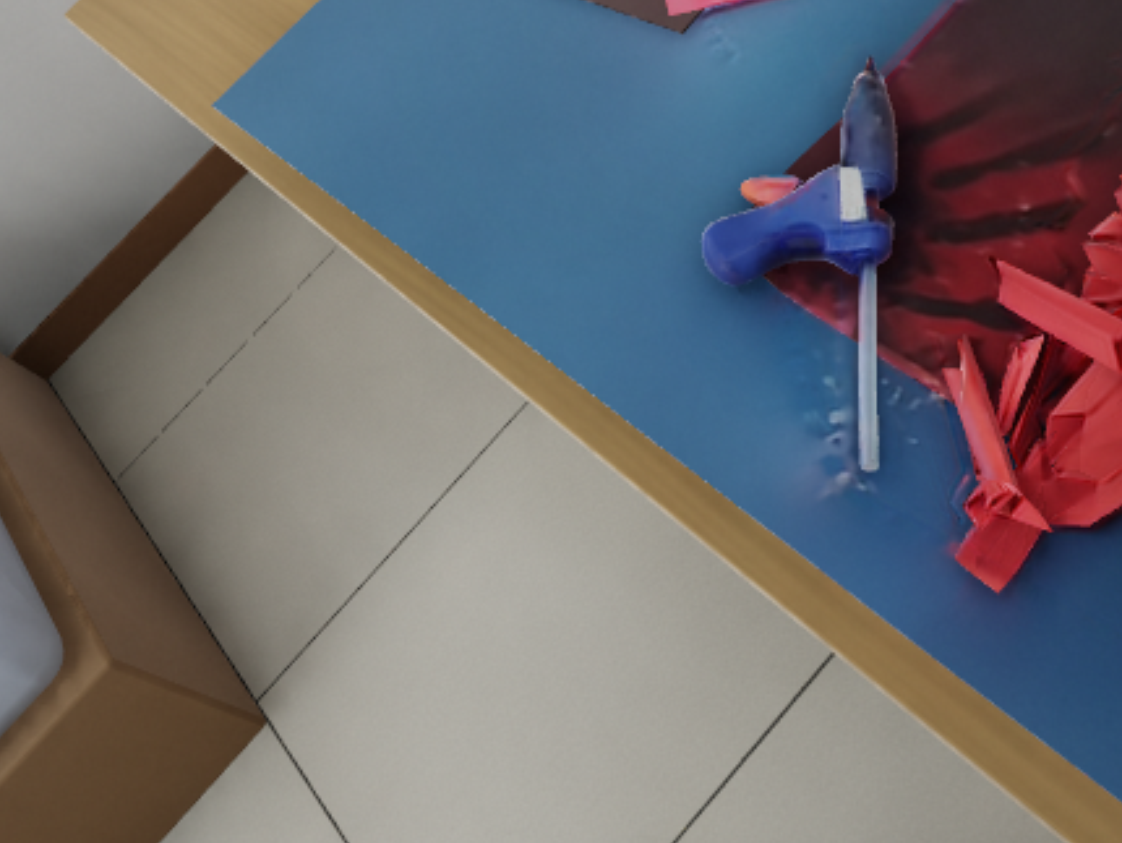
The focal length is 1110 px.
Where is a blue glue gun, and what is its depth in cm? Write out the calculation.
Position in the image: (797, 223)
Edge pixels: (701, 254), (879, 265)
Apparent span = sqrt((879 - 701)^2 + (265 - 254)^2) = 178 px
Real span: about 8.8 cm
Depth = focal length * real span / apparent span = 1110 * 8.8 / 178 = 54.9 cm
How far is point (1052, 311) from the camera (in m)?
0.463
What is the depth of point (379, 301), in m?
1.906
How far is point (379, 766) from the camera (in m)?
1.449
